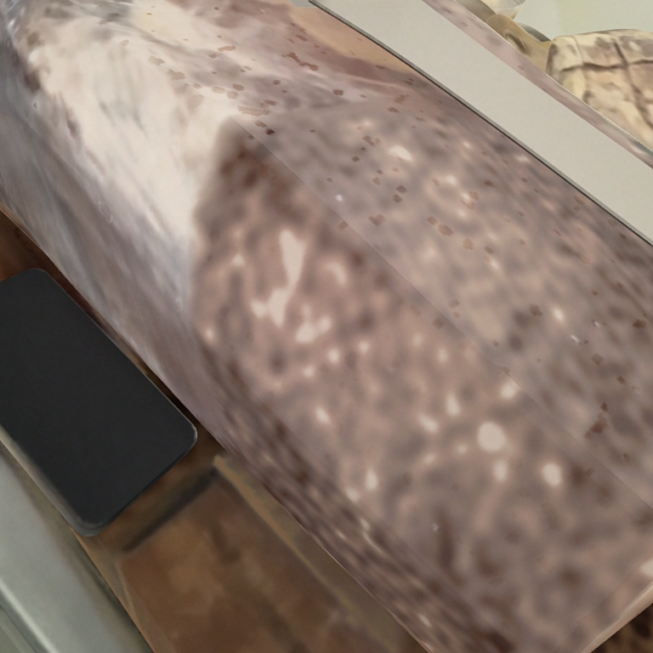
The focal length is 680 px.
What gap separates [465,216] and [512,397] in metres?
0.066

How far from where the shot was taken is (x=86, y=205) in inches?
10.86

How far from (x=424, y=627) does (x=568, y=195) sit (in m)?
0.175

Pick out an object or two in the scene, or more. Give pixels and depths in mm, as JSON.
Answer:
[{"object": "black rounded slab", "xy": [99, 450], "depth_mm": 322}]

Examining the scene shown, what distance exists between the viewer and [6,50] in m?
0.286

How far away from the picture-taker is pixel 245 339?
0.240 metres

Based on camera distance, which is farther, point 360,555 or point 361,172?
point 360,555

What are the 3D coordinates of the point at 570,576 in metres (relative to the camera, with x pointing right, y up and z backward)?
(0.076, -0.078, -0.213)

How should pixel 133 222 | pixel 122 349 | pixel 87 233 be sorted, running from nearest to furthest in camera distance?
pixel 133 222, pixel 87 233, pixel 122 349

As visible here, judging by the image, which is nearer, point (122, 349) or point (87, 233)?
point (87, 233)

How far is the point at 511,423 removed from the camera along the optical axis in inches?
8.27

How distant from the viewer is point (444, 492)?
0.223 metres

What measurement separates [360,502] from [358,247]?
0.088m

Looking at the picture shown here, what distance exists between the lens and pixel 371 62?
0.283 meters

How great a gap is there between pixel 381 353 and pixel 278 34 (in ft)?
0.475

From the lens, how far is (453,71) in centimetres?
27.1

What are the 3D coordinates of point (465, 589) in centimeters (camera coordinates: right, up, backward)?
(4.7, -8.8, -22.9)

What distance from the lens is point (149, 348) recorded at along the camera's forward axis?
292mm
